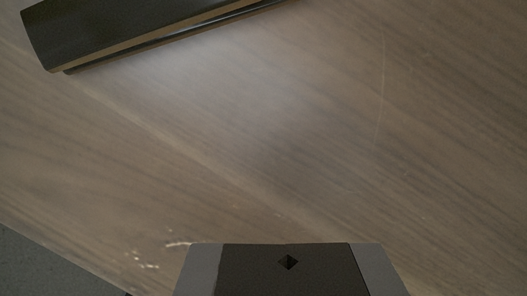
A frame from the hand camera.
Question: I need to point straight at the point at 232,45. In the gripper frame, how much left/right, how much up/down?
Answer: left 2.2 centimetres and up 3.3 centimetres

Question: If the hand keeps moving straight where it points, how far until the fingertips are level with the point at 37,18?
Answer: about 15.1 centimetres

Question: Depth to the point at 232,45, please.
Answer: about 24.5 centimetres

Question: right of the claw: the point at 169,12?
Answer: no

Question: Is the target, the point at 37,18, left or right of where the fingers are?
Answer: left

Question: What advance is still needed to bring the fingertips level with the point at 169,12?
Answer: about 13.7 centimetres

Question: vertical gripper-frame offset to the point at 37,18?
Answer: up 4.7 centimetres

